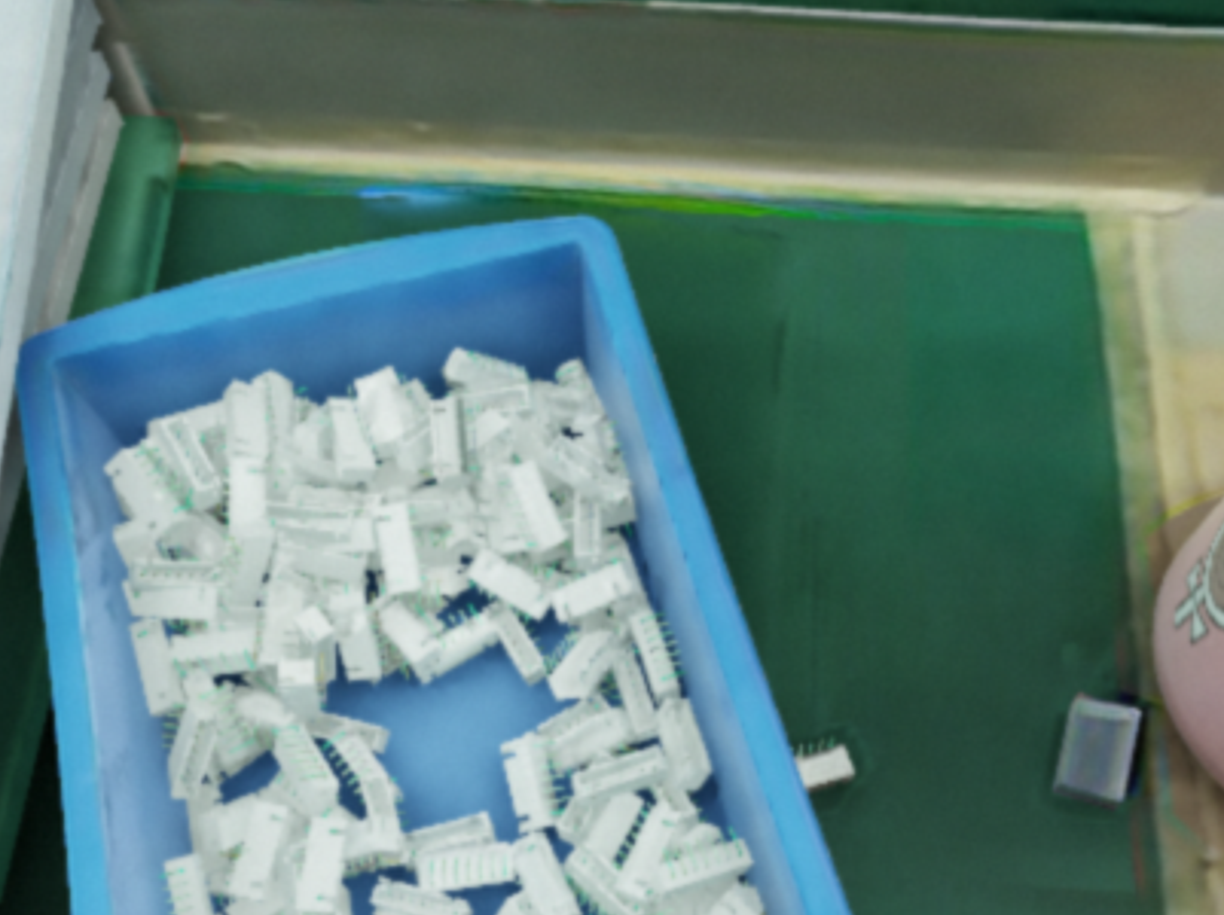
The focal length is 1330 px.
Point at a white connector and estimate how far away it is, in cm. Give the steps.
Pixel: (456, 416)
Endpoints: (451, 399), (458, 487)
Apparent size = sqrt((458 - 451)^2 + (487 - 399)^2) = 88 px
True size ≈ 2.1 cm
Distance = focal length * true size / apparent size = 1330 * 2.1 / 88 = 31.7 cm
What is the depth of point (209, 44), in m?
0.352
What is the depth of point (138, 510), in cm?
29.5
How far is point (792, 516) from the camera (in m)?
0.335
